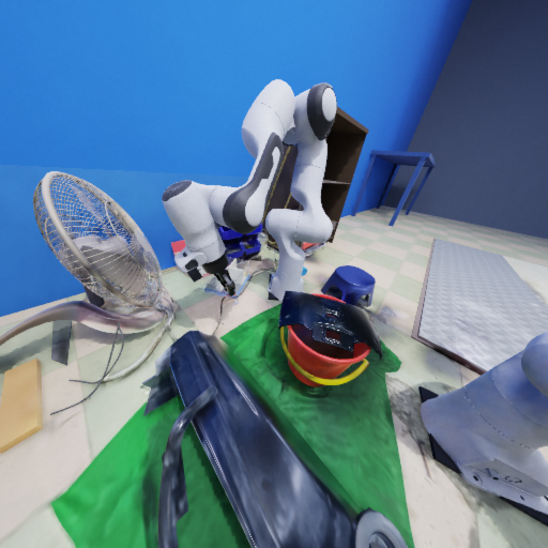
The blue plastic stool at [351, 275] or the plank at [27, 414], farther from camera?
the blue plastic stool
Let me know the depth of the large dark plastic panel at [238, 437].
28.1 centimeters
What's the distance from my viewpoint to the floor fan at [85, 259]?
35.5 centimeters
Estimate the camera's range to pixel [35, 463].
32.0 centimeters
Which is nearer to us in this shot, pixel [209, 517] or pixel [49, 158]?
pixel [209, 517]
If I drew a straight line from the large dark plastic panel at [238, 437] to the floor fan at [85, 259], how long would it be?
46.6 centimeters
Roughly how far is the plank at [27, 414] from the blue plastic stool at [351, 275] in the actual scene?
102.7 centimeters
